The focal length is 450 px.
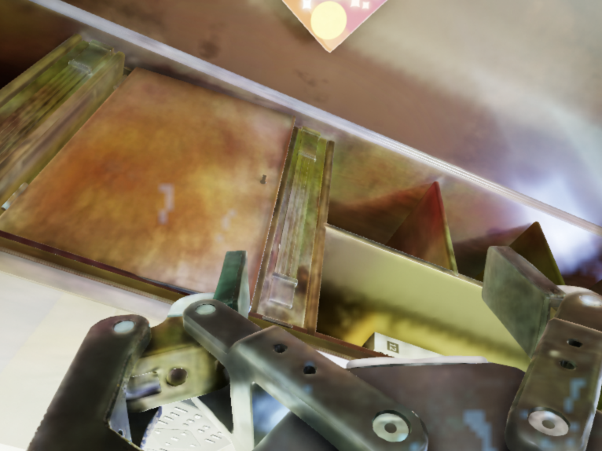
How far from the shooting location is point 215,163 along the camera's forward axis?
1.130 feet

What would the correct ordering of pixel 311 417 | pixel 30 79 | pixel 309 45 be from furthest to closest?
1. pixel 309 45
2. pixel 30 79
3. pixel 311 417

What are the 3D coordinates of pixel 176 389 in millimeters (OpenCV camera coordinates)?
(-30, 40, 110)

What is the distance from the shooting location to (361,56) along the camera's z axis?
387mm

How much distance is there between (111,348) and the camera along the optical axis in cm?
9.8

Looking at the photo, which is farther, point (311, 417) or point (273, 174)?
point (273, 174)

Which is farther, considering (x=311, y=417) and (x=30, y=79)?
(x=30, y=79)

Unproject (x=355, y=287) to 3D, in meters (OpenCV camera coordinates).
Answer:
(0.047, 0.053, 0.387)

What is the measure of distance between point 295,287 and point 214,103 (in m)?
0.20

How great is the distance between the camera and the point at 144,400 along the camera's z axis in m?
0.11

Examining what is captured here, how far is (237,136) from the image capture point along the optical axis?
14.87 inches

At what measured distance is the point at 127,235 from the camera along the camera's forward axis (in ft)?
0.90

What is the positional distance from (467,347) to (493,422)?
375mm

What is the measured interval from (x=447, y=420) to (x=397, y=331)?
352 mm

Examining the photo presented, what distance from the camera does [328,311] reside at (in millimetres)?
414

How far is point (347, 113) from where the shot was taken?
42.5 centimetres

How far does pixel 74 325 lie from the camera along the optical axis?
25.1 centimetres

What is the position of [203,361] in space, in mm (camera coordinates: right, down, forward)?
(-24, 33, 111)

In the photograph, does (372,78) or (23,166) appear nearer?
(23,166)

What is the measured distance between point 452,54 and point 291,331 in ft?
0.89

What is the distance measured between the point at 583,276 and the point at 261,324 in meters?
0.44

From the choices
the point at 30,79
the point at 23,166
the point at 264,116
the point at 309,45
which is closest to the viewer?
the point at 23,166

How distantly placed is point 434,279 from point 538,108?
7.20 inches
